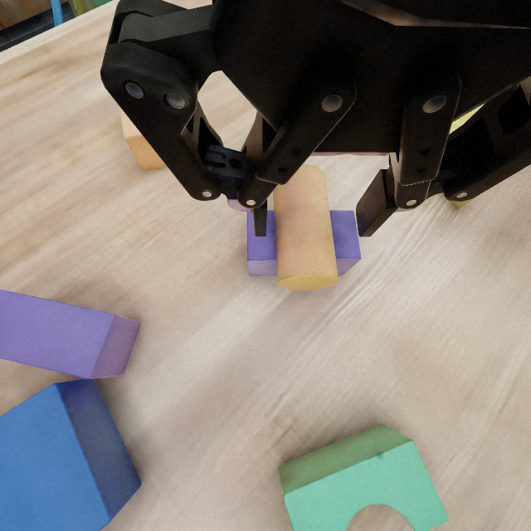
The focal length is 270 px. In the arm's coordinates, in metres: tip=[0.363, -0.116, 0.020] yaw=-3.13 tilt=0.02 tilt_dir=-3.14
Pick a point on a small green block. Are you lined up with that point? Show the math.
Small green block: at (344, 465)
Spot straight below the gripper: (302, 244)
Gap right in the image ~ 0.014 m
Gap up in the image ~ -0.133 m
Image right, in the arm's axes = (cos(yaw), sin(yaw)) = (cos(-3.13), sin(-3.13)) = (-1.000, -0.012)
Image up, in the arm's axes = (-sin(yaw), cos(yaw)) = (0.012, -1.000)
Move = gap right * image right + gap up * image up = 0.014 * (-1.000, -0.012) + (-0.133) * (0.012, -1.000) = (-0.016, 0.133) m
Target = tip + move = (0.363, -0.116) + (-0.016, 0.133) = (0.347, 0.017) m
Distance to move = sqrt((-0.016)**2 + 0.133**2) = 0.134 m
Lined up (within 0.02 m)? 0.134 >= 0.02, so no
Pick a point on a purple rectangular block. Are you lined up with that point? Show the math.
Purple rectangular block: at (26, 316)
Spot straight below the gripper: (302, 244)
Gap right in the image ~ -0.168 m
Gap up in the image ~ -0.056 m
Image right, in the arm's axes = (cos(yaw), sin(yaw)) = (cos(-3.13), sin(-3.13)) = (-1.000, -0.012)
Image up, in the arm's axes = (-sin(yaw), cos(yaw)) = (0.012, -1.000)
Move = gap right * image right + gap up * image up = -0.168 * (-1.000, -0.012) + (-0.056) * (0.012, -1.000) = (0.167, 0.058) m
Target = tip + move = (0.363, -0.116) + (0.167, 0.058) = (0.530, -0.058) m
Distance to move = sqrt(0.167**2 + 0.058**2) = 0.177 m
Lined up (within 0.02 m)? 0.177 >= 0.02, so no
